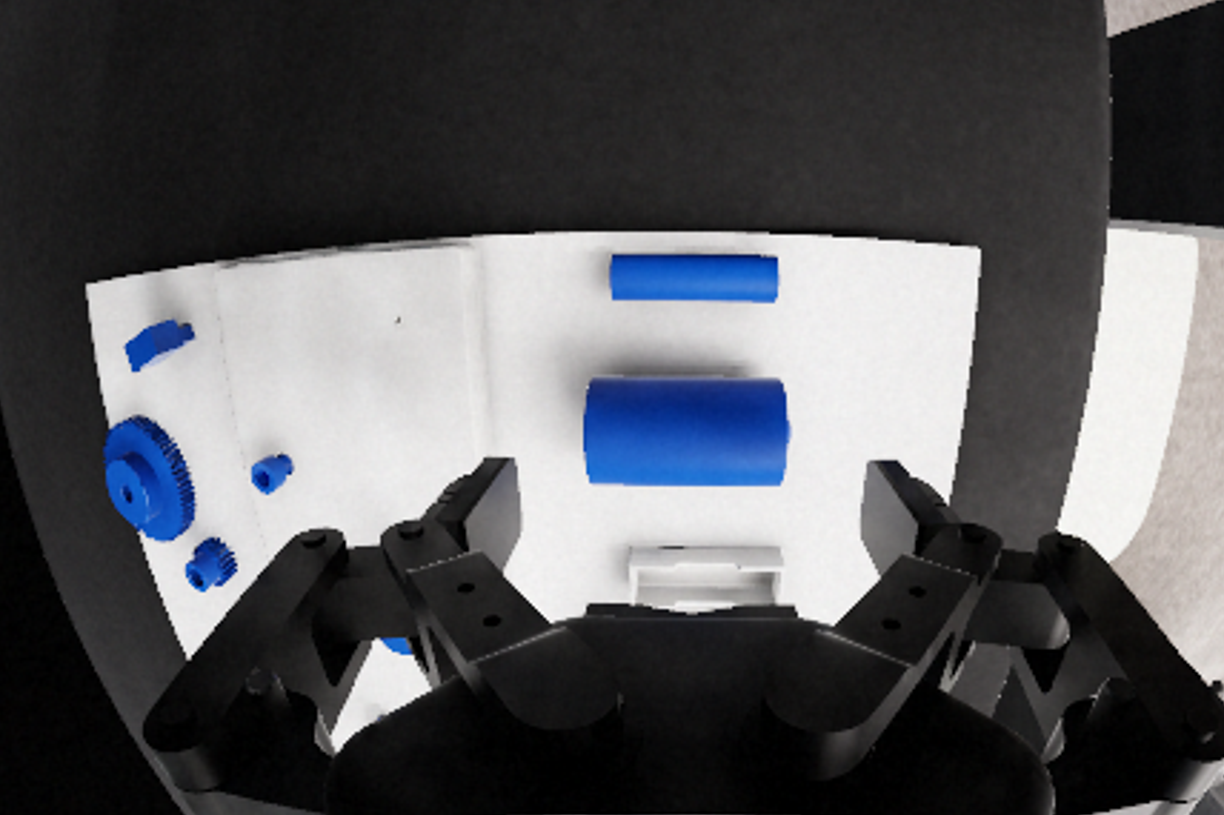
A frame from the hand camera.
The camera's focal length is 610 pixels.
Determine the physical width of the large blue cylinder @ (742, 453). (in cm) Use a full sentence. The real width of the large blue cylinder @ (742, 453) is roughly 3.1 cm.
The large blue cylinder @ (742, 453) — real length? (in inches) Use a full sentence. The length of the large blue cylinder @ (742, 453) is about 2.3 in.
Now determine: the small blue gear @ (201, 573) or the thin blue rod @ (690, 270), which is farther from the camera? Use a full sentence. Ranking the small blue gear @ (201, 573) and the thin blue rod @ (690, 270) by depth, the farther comes out as the small blue gear.
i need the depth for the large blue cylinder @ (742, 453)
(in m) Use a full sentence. The large blue cylinder @ (742, 453) has a depth from the camera of 0.169 m.
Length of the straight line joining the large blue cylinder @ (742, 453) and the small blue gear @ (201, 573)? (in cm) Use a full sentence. The actual distance between the large blue cylinder @ (742, 453) and the small blue gear @ (201, 573) is close to 24.0 cm.
